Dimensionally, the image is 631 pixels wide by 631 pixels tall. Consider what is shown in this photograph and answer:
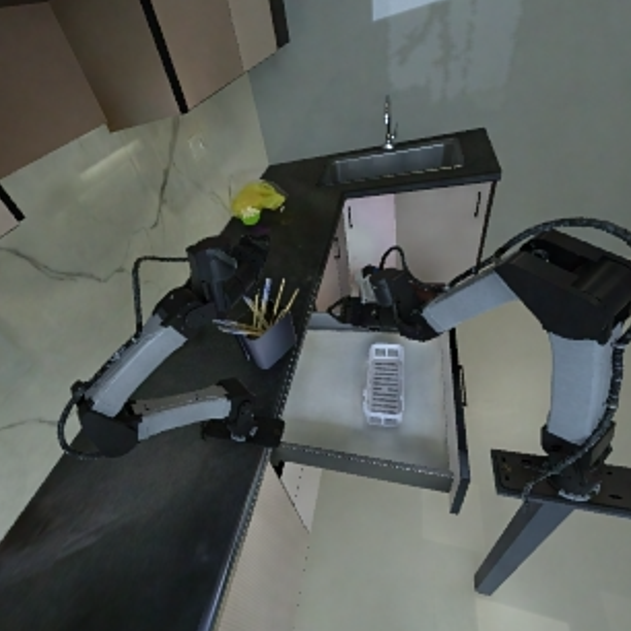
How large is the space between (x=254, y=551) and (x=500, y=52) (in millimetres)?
2262

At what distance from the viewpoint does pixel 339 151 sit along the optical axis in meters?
2.192

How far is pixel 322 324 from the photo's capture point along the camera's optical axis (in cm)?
131.6

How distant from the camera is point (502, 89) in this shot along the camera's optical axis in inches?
75.88

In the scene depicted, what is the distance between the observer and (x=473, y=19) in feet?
5.799

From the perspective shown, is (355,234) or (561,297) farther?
(355,234)

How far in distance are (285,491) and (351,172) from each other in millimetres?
1774

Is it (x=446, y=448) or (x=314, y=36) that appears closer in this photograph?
(x=446, y=448)

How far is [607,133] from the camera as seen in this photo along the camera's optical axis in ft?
6.586

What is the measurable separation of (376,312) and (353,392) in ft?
1.363

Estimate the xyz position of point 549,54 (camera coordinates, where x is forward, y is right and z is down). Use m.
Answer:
(1.829, 0.978, -1.134)

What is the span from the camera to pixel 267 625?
0.844m

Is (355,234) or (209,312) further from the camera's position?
(355,234)

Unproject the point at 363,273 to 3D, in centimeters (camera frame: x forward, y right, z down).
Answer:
(83.1, 8.8, -8.5)

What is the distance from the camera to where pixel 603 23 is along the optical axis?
1.753 m

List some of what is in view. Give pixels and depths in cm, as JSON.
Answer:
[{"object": "dark grey chopstick container", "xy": [256, 349], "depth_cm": 88.7}, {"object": "yellow bag", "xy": [258, 188], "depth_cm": 184.2}]

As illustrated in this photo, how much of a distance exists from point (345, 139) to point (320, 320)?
1.346m

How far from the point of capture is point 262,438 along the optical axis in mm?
767
